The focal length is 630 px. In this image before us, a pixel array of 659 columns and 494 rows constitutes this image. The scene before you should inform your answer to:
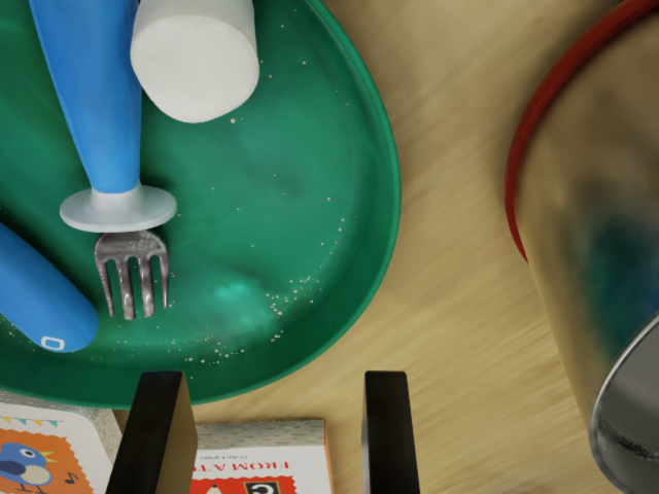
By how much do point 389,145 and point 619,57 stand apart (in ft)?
0.185

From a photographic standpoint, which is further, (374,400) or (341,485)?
(341,485)

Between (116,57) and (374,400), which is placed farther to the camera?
(116,57)

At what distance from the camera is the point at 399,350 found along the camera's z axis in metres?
0.250

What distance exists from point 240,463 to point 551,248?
18.6cm

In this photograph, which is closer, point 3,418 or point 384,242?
point 384,242

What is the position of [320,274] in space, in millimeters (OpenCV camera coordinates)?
(-3, 9, 218)

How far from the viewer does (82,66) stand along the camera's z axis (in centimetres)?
14.8

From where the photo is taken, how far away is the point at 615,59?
0.146m

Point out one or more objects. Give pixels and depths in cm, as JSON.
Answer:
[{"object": "blue handled spoon", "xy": [32, 282], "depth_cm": 19.9}, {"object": "blue handled fork", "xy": [96, 69], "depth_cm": 14.9}]

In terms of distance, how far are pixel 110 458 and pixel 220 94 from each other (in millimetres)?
175

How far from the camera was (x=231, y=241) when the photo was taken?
0.208 metres

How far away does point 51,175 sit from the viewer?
0.626ft

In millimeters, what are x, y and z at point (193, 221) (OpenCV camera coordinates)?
(-44, -8, 203)

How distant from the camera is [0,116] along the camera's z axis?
0.583 ft

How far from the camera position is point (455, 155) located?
0.625 ft

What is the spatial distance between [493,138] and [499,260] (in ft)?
0.164

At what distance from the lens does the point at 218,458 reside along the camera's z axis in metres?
0.277
